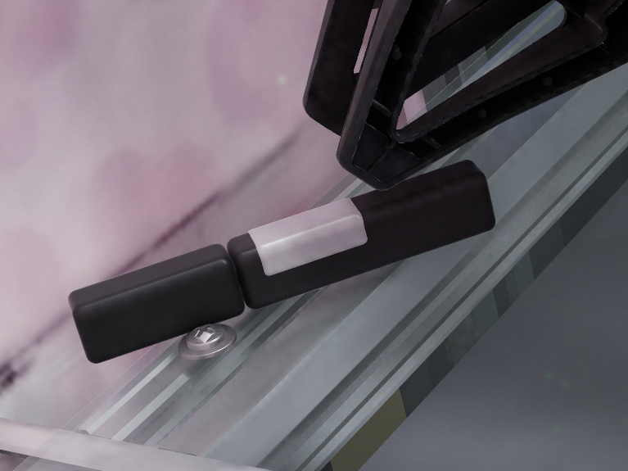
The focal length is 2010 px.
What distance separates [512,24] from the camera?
495mm

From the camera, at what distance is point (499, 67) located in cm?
45.9

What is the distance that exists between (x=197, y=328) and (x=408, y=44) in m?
0.086

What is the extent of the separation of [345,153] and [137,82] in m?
0.092

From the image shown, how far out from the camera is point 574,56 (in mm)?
445

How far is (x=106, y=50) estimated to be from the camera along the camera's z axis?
517 millimetres

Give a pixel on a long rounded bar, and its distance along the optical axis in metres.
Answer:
[460, 195], 0.484 metres

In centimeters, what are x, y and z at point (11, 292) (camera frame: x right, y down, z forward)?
(-7.5, 1.4, 49.8)

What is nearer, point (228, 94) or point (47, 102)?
point (47, 102)

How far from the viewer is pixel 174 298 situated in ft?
1.561

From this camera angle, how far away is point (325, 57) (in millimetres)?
485

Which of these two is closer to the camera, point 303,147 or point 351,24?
point 351,24

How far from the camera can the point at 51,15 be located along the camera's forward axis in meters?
0.500

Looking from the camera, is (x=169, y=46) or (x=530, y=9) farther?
(x=169, y=46)

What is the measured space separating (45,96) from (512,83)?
0.123 metres

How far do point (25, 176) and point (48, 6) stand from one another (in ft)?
0.140

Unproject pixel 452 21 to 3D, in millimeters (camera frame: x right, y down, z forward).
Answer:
(34, -52, 492)

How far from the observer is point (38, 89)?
0.499m
